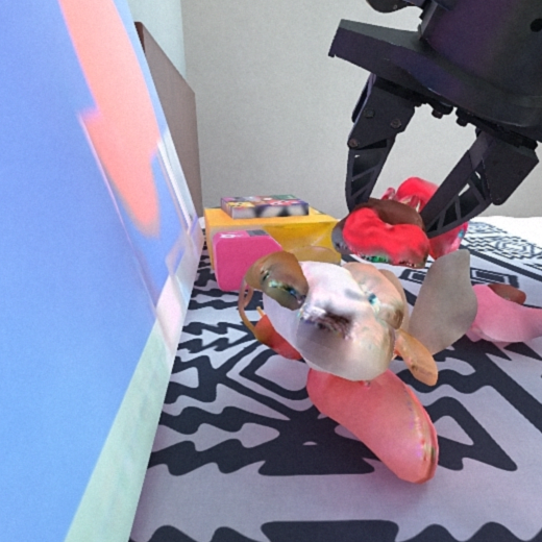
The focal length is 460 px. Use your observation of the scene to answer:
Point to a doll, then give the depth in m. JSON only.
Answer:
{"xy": [512, 316], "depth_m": 0.367}

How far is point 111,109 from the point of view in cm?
39.0

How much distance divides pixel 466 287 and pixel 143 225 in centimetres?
25.6

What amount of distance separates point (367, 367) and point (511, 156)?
0.141 metres

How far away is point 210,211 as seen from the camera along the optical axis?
0.729m

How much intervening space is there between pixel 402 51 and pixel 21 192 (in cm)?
18.5

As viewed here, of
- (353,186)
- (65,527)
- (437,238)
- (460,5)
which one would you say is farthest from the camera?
(437,238)

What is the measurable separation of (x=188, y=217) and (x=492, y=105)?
511 mm

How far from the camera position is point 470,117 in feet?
0.802

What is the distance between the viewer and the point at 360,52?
0.229 m

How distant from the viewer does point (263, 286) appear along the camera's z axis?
196 millimetres

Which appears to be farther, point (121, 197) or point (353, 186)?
point (121, 197)

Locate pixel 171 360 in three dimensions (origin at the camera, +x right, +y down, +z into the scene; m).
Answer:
(-0.076, 0.068, 0.347)

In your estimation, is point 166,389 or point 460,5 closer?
point 460,5

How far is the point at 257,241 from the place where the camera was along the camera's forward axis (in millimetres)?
519

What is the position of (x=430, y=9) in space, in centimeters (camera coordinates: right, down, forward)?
(7.7, -12.5, 22.0)

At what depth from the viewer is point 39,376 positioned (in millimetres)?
163

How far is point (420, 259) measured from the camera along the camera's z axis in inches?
10.09
